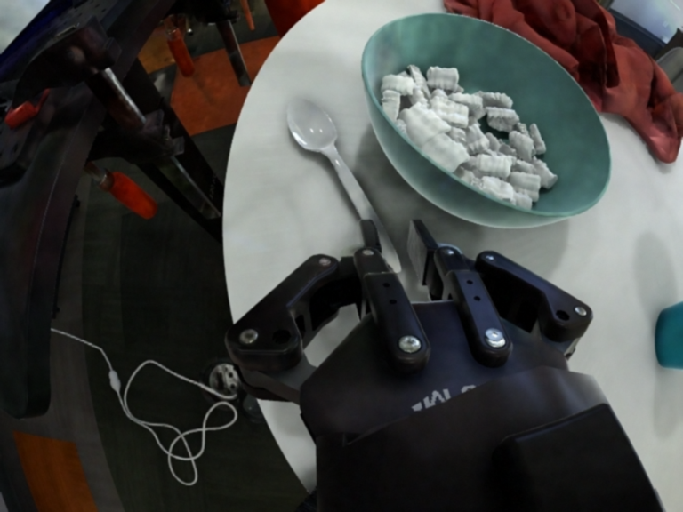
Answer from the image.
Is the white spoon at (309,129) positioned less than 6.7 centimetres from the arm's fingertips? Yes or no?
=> No.
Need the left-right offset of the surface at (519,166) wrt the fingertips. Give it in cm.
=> Right: 9.6 centimetres.
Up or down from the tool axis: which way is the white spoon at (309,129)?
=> Up.
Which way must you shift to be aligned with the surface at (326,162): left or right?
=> Left.
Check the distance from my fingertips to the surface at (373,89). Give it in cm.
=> 9.6 centimetres.
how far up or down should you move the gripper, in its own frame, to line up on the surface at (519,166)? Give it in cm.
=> Up: 3.9 centimetres.
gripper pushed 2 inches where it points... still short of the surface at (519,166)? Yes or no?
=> No.
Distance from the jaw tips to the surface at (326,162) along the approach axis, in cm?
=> 5.1 centimetres.
